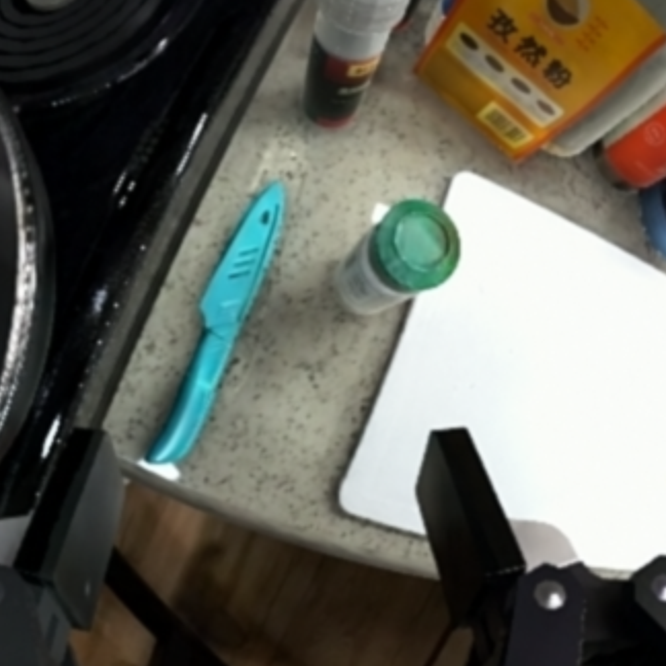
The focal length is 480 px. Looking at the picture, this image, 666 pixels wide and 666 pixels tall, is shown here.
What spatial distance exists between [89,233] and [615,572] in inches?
18.82

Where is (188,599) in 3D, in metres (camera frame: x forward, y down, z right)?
(1.063, 0.700, -0.334)

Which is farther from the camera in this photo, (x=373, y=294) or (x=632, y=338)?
(x=632, y=338)

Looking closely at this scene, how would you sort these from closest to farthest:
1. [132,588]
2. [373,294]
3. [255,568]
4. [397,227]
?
[397,227] < [373,294] < [132,588] < [255,568]

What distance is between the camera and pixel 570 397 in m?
0.326

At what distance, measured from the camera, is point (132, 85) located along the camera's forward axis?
0.246 m

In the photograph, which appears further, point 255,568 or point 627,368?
point 255,568

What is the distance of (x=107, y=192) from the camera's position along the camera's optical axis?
0.240 metres

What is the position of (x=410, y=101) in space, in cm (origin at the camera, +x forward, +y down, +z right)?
(32.9, -17.2, 6.3)

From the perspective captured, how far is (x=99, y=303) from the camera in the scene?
0.226 meters

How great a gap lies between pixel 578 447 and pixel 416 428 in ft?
0.444

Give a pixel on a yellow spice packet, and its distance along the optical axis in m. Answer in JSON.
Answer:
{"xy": [514, 21], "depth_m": 0.237}

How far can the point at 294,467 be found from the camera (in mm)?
297

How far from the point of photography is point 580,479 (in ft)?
1.062

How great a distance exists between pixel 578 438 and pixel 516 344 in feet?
0.305

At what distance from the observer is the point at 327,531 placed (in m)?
0.298

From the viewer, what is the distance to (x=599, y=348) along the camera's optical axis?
33.3 cm

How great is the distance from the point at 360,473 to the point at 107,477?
0.742 feet
